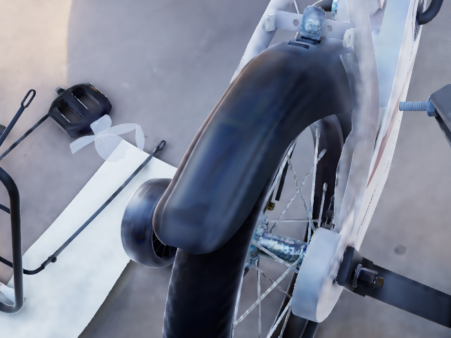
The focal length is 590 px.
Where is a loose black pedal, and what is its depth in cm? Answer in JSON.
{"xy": [65, 96], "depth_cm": 84.9}
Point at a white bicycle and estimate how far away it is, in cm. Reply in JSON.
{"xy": [207, 208], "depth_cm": 34.3}
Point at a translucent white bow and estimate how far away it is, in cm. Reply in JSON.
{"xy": [109, 152], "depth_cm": 79.9}
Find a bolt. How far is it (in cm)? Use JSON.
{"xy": [431, 112], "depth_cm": 33.1}
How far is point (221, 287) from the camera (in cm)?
37.1
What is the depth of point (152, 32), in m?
0.919
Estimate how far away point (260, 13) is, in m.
0.910
